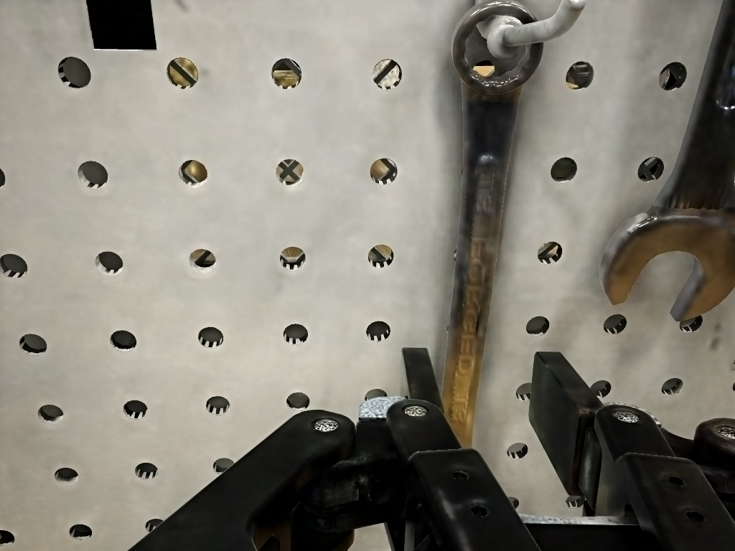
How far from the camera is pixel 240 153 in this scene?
0.160 metres

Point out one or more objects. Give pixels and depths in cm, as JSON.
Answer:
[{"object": "smaller wrench", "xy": [487, 94], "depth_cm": 14.9}]

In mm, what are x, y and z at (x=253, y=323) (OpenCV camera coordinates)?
(-34, 14, 182)

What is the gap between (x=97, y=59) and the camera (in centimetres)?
14.6

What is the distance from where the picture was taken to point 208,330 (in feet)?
1.209

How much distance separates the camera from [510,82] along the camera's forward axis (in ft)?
0.477

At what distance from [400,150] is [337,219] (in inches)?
1.02

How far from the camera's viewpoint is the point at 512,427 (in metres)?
0.210

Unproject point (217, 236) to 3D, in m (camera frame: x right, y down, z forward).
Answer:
(-0.042, -0.011, 0.169)

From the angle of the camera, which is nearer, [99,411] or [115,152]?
[115,152]

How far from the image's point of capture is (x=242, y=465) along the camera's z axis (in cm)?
10.5

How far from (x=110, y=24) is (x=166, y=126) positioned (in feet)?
0.085

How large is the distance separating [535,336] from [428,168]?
0.221 feet

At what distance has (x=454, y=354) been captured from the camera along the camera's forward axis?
7.12 inches

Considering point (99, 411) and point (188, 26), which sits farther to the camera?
point (99, 411)

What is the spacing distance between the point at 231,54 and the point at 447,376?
10.8 centimetres

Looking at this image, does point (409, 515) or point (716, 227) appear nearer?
point (409, 515)

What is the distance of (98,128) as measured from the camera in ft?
0.502
